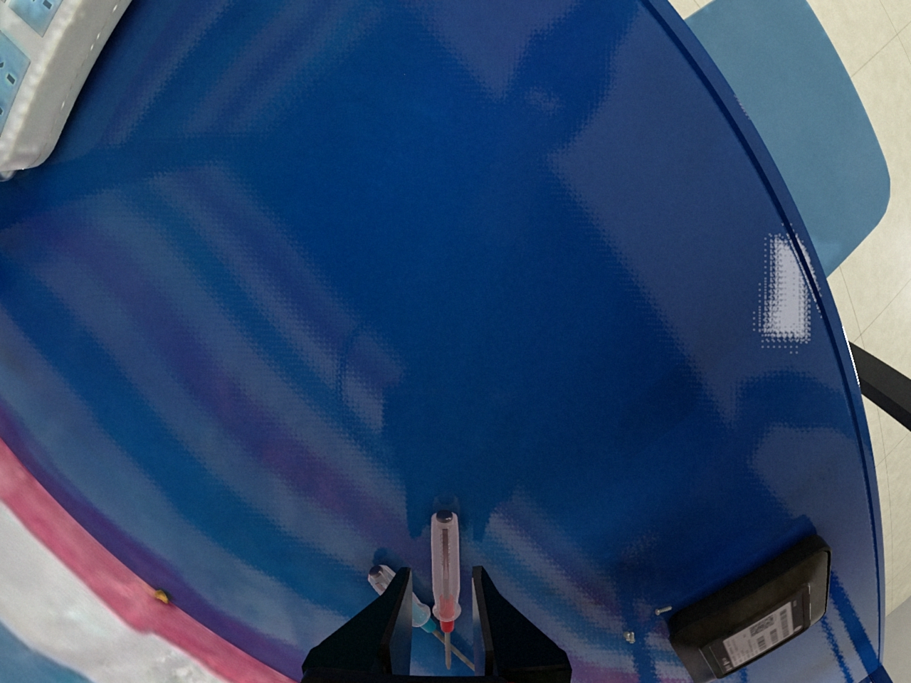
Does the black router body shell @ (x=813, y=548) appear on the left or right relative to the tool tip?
right
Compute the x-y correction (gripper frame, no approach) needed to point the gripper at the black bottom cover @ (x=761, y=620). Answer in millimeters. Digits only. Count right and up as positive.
[+191, -56]
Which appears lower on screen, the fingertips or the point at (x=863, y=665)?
The point at (x=863, y=665).
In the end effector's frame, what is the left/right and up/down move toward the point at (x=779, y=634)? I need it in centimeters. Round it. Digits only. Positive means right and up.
[+22, -8]
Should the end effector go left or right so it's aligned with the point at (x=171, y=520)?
left
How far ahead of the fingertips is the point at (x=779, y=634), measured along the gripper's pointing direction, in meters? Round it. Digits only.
0.03
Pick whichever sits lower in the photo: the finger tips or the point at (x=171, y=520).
The finger tips.
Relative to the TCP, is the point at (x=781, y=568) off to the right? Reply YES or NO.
YES.
